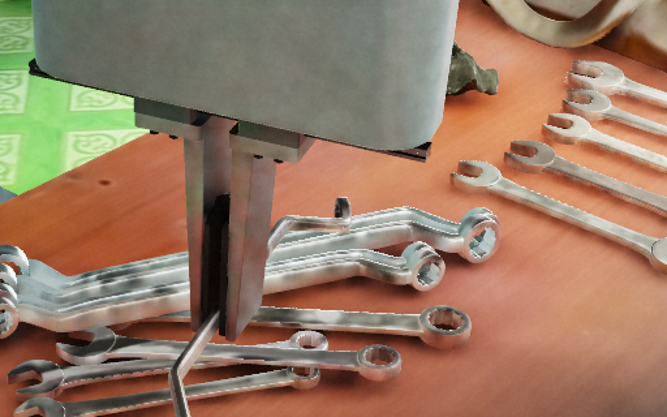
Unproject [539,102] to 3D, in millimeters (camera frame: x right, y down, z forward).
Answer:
(128, -66, 886)

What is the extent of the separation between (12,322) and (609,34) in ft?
1.602

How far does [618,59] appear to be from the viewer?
95.0cm

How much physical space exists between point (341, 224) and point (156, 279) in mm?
92

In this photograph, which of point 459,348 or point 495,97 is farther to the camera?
point 495,97

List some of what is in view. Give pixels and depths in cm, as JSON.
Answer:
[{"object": "thin offset ring wrench", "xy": [203, 340], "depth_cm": 55.4}, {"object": "dark open end wrench", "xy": [543, 153], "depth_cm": 81.4}, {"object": "large combination wrench", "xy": [433, 313], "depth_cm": 66.6}, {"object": "long offset ring wrench", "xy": [421, 233], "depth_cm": 71.4}]

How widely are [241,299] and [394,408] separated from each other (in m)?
0.098

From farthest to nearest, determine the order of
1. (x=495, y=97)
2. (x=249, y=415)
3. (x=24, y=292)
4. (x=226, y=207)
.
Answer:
(x=495, y=97), (x=24, y=292), (x=249, y=415), (x=226, y=207)

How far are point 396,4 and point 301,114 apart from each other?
0.056 metres

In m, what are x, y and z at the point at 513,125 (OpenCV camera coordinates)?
(0.108, -0.050, 0.855)

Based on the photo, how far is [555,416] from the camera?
0.621 meters

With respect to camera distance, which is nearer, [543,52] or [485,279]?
[485,279]

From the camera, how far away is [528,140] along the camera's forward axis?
2.759 ft

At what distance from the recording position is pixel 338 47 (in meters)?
0.481

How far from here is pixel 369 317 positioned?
2.173 ft

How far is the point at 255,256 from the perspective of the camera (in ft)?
1.849

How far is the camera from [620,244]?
748mm

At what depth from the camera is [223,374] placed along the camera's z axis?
62.8cm
